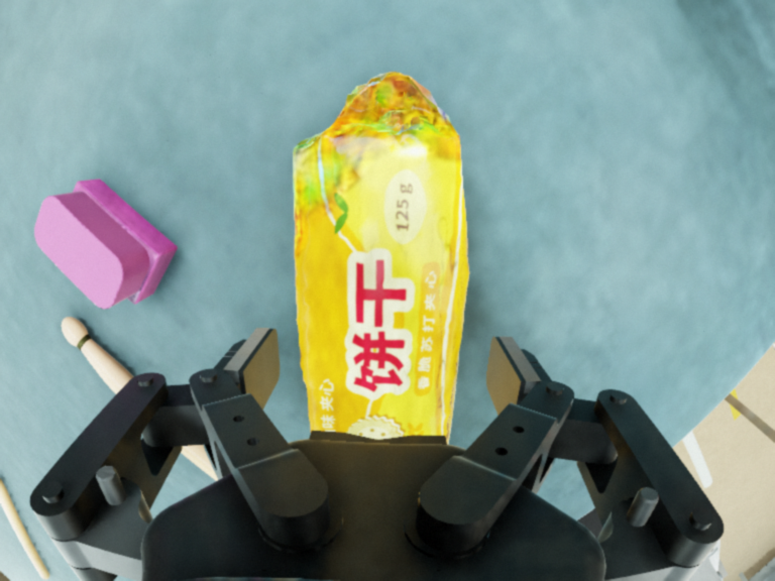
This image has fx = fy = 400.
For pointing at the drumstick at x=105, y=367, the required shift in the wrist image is down.
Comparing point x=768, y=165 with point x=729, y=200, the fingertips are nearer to point x=729, y=200.
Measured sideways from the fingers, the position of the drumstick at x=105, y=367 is 0.157 metres to the left.
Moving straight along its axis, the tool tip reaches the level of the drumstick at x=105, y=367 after 0.021 metres.
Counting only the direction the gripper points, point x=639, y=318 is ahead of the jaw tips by 0.036 metres.
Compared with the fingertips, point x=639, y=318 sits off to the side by 0.136 metres to the right.
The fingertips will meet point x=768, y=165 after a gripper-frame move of 0.233 metres to the right, 0.094 metres up and 0.036 metres forward.
